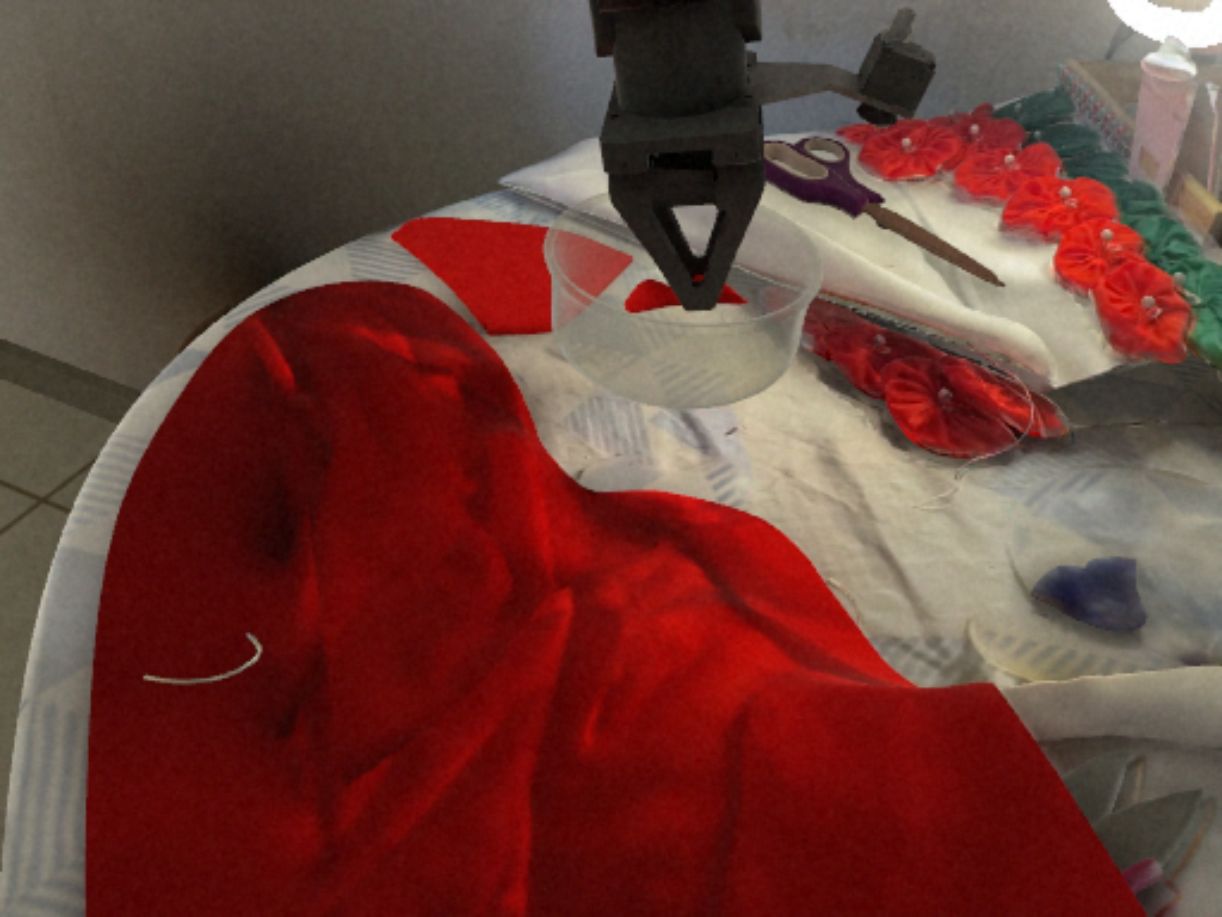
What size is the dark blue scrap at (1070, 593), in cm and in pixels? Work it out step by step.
Real size ≈ 4.3 cm
Endpoints: (1031, 593), (1138, 593)
Apparent size = 1138 - 1031 = 107 px
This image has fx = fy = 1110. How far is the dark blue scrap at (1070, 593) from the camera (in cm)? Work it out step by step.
Depth = focal length · real size / apparent size = 1110 · 4.3 / 107 = 44.6 cm
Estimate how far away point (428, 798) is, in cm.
35.5
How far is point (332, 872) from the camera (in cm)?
33.6
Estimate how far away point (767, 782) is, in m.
0.315
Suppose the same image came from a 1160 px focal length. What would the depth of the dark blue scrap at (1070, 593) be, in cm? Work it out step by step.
Depth = focal length · real size / apparent size = 1160 · 4.3 / 107 = 46.6 cm
